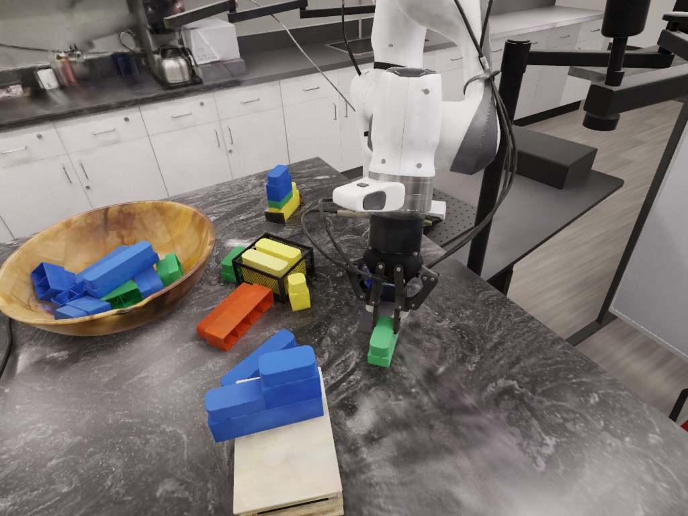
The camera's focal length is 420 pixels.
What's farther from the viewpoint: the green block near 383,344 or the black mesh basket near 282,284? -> black mesh basket
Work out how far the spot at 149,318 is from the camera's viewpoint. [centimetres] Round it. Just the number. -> 67
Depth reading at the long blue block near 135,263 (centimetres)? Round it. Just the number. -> 75
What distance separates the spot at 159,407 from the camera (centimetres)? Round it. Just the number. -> 58
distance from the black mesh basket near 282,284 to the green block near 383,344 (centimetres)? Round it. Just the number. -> 22
